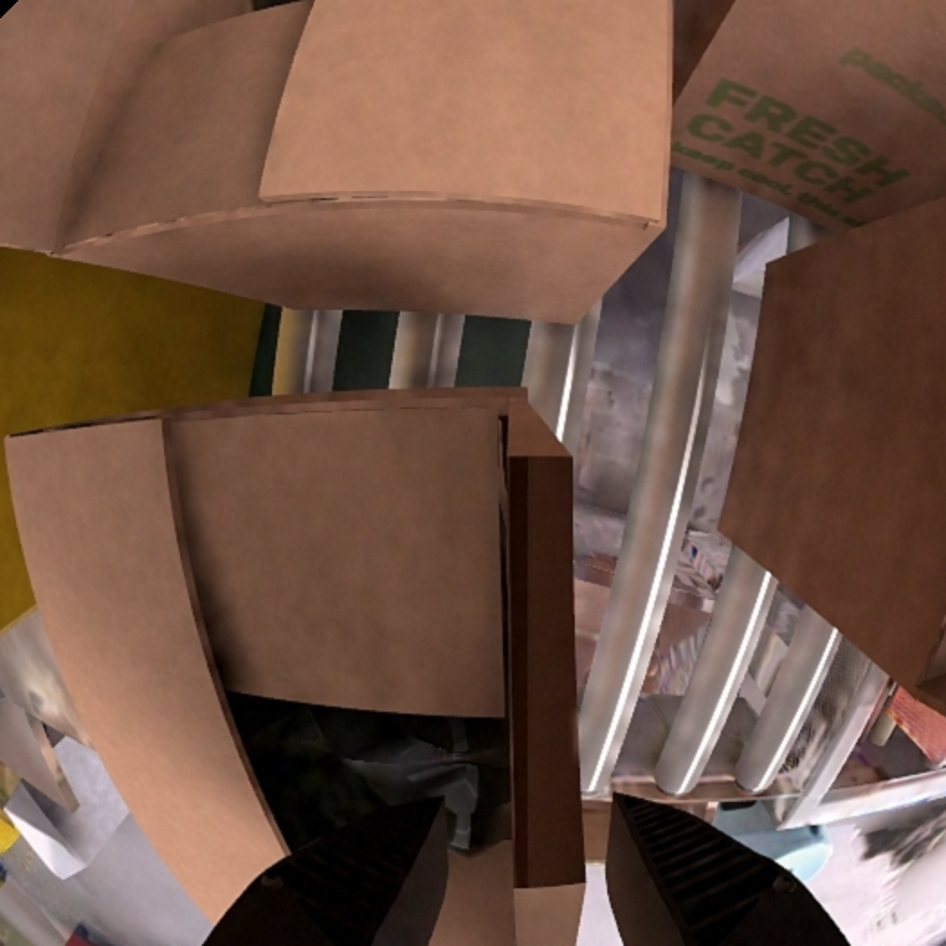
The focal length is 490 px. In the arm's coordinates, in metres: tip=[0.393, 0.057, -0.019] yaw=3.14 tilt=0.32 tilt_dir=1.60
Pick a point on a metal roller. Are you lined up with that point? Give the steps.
Metal roller: pixel (757, 584)
Going straight down, the gripper lands at: (527, 662)
Error right in the picture: about 0.103 m
Error up in the picture: about 0.014 m
Picture right, in the arm's axes = (cos(yaw), sin(yaw)) = (cos(3.14), sin(3.14)) = (-1.000, 0.002)
Picture up, in the arm's axes = (-sin(yaw), cos(yaw)) = (-0.002, -1.000)
Move = error right * picture right + error up * picture up = 0.103 * (-1.000, 0.002) + 0.014 * (-0.002, -1.000) = (-0.103, -0.014) m
New position = tip + move = (0.393, 0.057) + (-0.103, -0.014) = (0.290, 0.043) m
Length of the move = sqrt((-0.103)^2 + (-0.014)^2) = 0.104 m
Lined up (within 0.02 m)? 0.104 >= 0.02, so no
